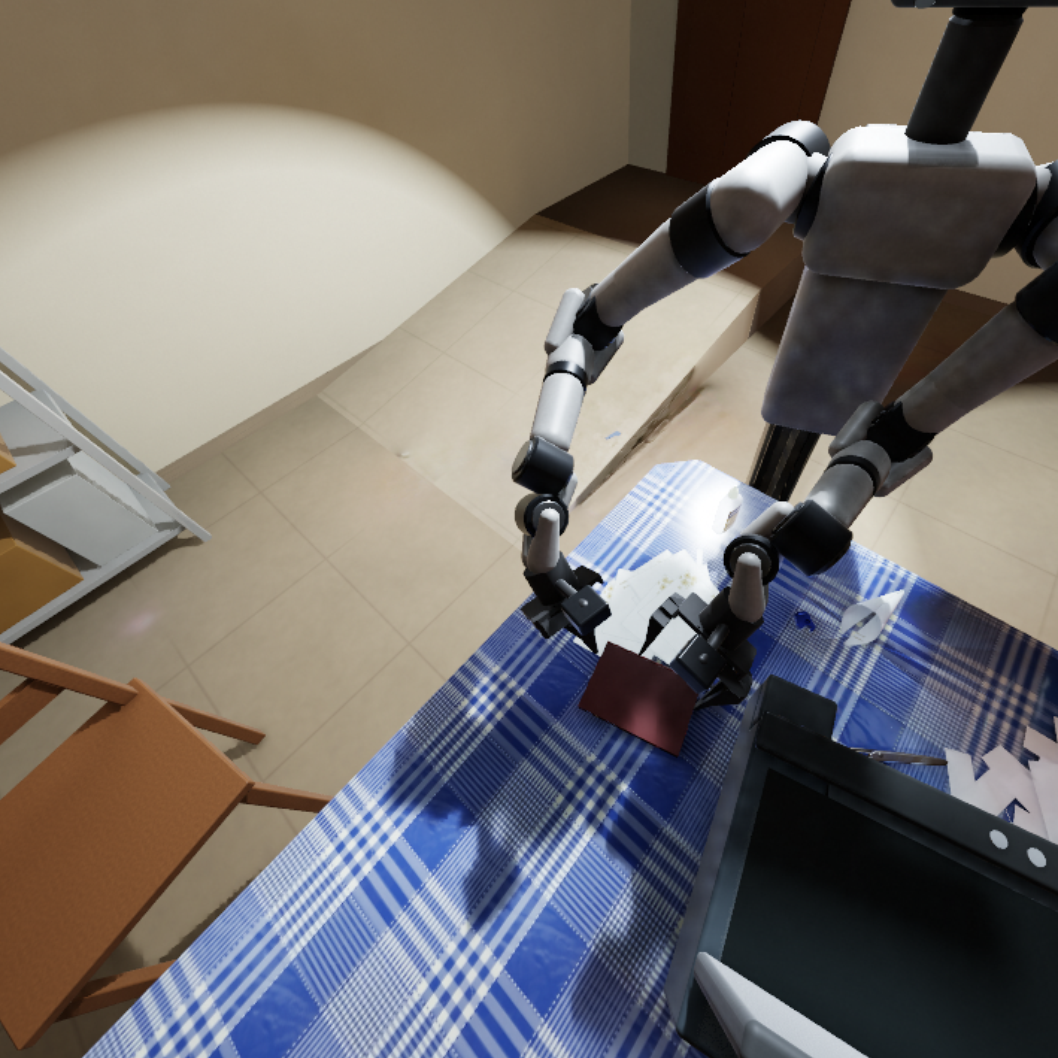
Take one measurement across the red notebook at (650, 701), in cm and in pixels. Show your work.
Real size ≈ 14.9 cm
Edges: (593, 673), (689, 721)
Size in the image = √((689 - 593)² + (721 - 673)²) = 107 px
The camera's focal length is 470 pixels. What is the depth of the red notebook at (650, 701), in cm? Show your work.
Depth = focal length × real size / size in the image = 470 × 14.9 / 107 = 65.4 cm
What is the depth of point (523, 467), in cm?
55.7
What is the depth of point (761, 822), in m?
0.47
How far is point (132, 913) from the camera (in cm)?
78.5
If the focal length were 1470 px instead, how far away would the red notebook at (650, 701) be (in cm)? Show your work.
Depth = focal length × real size / size in the image = 1470 × 14.9 / 107 = 204.7 cm
